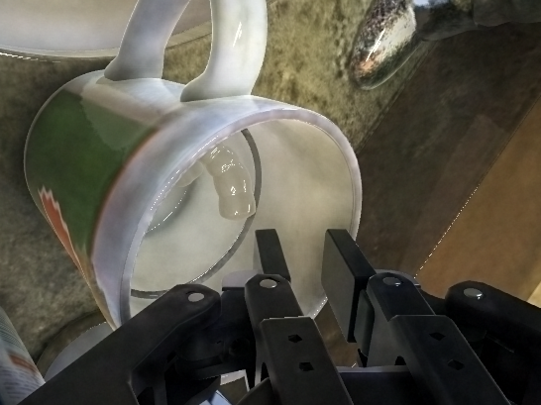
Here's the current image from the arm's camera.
Is the dental retainer at x=231, y=202 found on the right side of the jaws from the camera's view? (yes/no)

no

You're looking through the wrist camera. How would you move to aim straight at pixel x=469, y=69? Use millimeters. Answer in a sentence.

The horizontal and vertical correction to target pixel x=469, y=69 is 132 mm to the right and 46 mm up.

Relative to the TCP, is pixel x=80, y=104 off to the right? (yes/no)

no

In gripper-forward terms, how far away is the dental retainer at x=231, y=202 from the tips? Use millimeters. Answer in a sentence.

The gripper's remaining advance to be level with the dental retainer at x=231, y=202 is 34 mm.

Work out how far left or right pixel x=530, y=264 is from the claw. Use millimeters. Answer in a sentence.

The lateral move that lines the hand up with pixel x=530, y=264 is 128 mm to the right.

